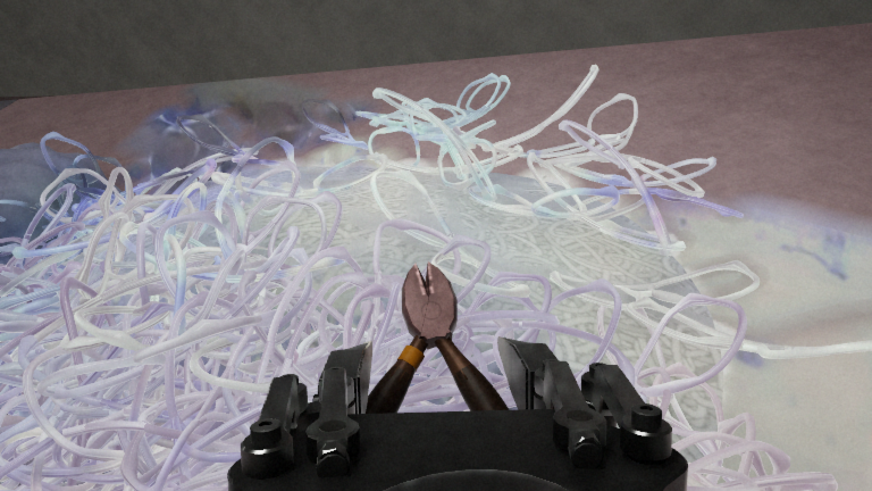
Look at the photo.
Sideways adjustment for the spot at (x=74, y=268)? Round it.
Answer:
26 cm left
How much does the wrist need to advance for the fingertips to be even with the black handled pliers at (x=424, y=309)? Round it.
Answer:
1 cm
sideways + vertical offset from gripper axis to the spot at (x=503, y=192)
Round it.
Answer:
7 cm right; 5 cm up
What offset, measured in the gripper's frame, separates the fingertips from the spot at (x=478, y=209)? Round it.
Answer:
4 cm right; 4 cm up; 23 cm forward
